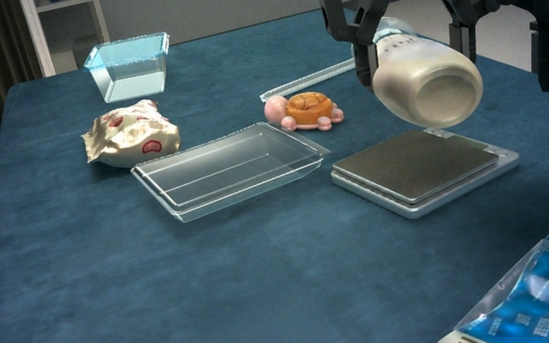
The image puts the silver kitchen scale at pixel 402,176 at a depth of 52 centimeters.
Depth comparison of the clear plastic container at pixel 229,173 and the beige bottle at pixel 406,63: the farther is the clear plastic container.
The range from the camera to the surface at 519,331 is 30 centimeters.
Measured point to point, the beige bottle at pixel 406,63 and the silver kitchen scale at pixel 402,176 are 10 centimeters apart.
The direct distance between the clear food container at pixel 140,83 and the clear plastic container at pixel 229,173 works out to 39 centimeters.
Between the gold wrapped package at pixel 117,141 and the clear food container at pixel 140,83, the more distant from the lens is the clear food container.
